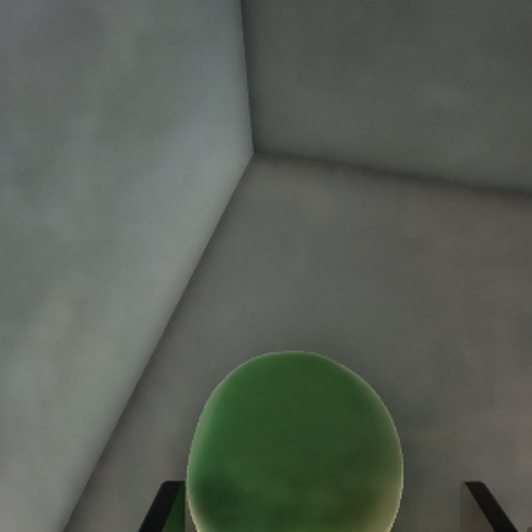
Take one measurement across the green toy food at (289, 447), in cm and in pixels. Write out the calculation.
Real size ≈ 6.4 cm
Edges: (192, 447), (399, 447)
Apparent size = 399 - 192 = 207 px
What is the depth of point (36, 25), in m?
0.133
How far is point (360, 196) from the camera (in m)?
0.307
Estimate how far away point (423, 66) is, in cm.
27.0
